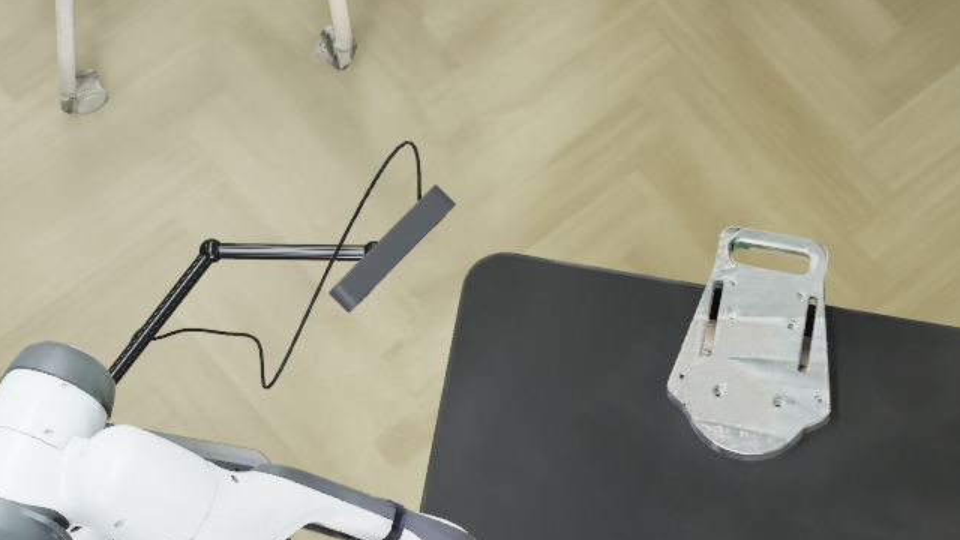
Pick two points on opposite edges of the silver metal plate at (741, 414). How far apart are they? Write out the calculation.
True size ≈ 16.3 cm
Opposite edges: (687, 334), (827, 358)
Size in the image = √((827 - 687)² + (358 - 334)²) = 142 px
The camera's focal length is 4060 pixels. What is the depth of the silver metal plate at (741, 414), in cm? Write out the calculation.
Distance = focal length · true size / size in the image = 4060 · 16.3 / 142 = 466.0 cm
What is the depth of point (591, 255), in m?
5.54
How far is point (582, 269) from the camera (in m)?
4.72
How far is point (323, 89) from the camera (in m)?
5.63
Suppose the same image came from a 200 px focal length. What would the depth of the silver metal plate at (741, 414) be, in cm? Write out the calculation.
Distance = focal length · true size / size in the image = 200 · 16.3 / 142 = 23.0 cm
